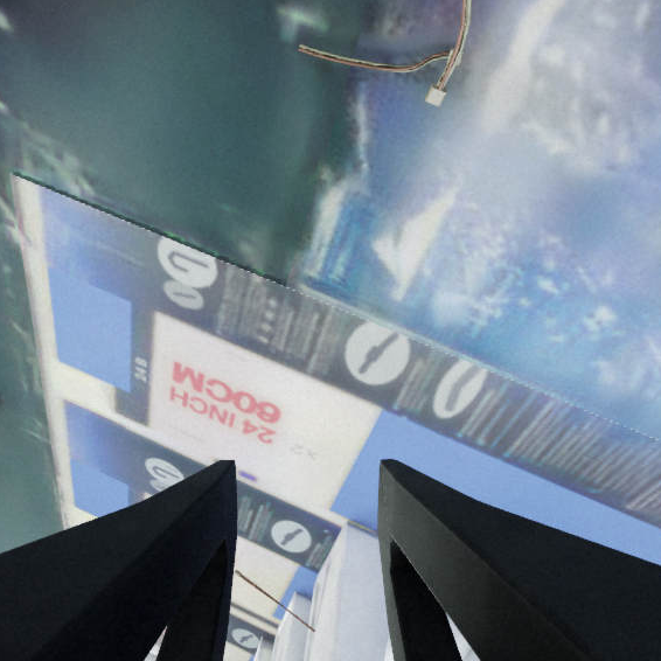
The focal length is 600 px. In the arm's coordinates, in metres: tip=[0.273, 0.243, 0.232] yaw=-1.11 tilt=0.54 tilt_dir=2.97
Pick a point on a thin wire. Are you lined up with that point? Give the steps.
Thin wire: at (439, 56)
Where the gripper would land: (440, 154)
Error right in the picture ≈ -0.005 m
Error up in the picture ≈ 0.034 m
Picture right, in the arm's axes = (cos(yaw), sin(yaw)) = (cos(-1.11), sin(-1.11)) = (0.445, -0.896)
Picture up, in the arm's axes = (-sin(yaw), cos(yaw)) = (0.896, 0.445)
Move = error right × picture right + error up × picture up = -0.005 × (0.445, -0.896) + 0.034 × (0.896, 0.445) = (0.028, 0.020) m
Goal = tip + move = (0.273, 0.243) + (0.028, 0.020) = (0.301, 0.263) m
Length of the move = √(0.028² + 0.020²) = 0.034 m
Lined up (within 0.02 m)? 0.034 ≥ 0.02, so no
